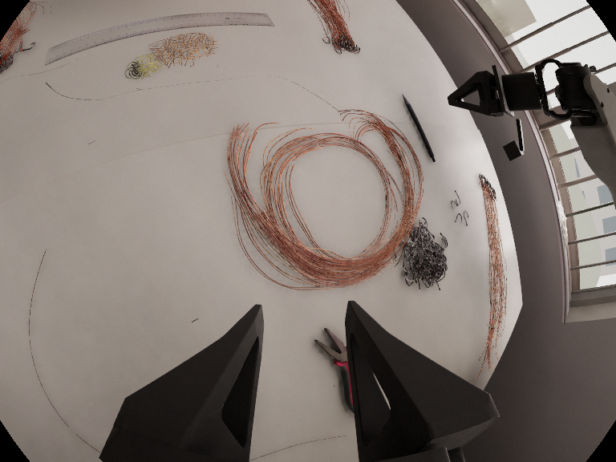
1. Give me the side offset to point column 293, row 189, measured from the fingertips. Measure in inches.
left: 0.4 inches
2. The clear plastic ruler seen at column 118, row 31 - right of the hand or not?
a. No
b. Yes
a.
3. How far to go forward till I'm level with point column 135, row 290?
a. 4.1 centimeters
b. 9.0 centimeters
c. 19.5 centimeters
a.
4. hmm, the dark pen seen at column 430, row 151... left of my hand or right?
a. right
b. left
a.
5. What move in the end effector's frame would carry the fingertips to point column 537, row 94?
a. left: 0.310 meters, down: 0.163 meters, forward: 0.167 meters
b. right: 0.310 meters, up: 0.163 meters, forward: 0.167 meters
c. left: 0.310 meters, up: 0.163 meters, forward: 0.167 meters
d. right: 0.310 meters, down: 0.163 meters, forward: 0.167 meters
b.
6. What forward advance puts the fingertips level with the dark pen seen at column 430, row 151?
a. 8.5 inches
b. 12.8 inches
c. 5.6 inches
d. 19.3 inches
b.
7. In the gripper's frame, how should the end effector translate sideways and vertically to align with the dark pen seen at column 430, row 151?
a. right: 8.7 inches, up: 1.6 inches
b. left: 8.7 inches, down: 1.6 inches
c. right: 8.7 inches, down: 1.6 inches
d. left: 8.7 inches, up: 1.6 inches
a.
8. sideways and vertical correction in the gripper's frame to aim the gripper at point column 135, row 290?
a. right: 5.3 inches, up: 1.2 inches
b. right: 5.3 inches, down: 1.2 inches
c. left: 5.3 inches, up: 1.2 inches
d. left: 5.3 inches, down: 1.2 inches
d.
